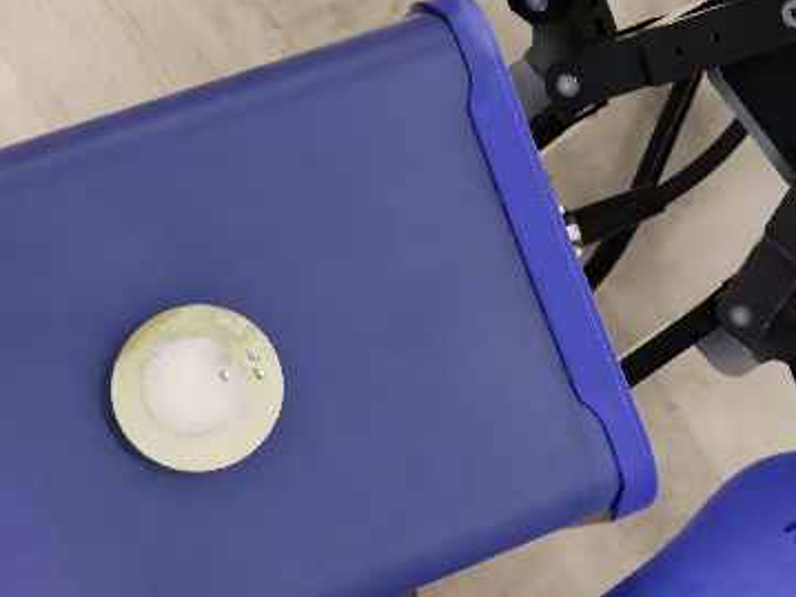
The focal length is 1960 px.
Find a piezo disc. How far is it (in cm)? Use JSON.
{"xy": [178, 413], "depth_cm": 31.9}
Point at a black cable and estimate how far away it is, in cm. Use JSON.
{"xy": [721, 147], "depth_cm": 47.2}
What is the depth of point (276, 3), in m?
0.476
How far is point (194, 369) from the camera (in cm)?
32.0
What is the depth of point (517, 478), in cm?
33.6
